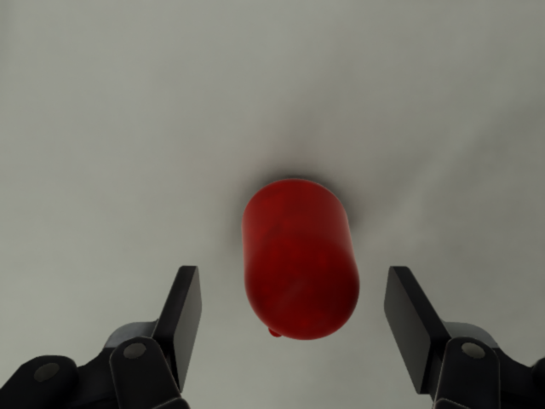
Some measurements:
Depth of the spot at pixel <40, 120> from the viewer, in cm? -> Somewhere near 15.0 centimeters.
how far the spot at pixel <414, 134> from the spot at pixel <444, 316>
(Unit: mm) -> Just about 111 millimeters.
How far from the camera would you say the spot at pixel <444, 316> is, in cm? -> It's roughly 20.4 centimeters from the lens.
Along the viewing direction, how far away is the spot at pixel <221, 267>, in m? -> About 0.188 meters from the camera.
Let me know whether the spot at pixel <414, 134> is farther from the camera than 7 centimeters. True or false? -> True.
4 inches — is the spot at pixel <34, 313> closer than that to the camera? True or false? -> False.
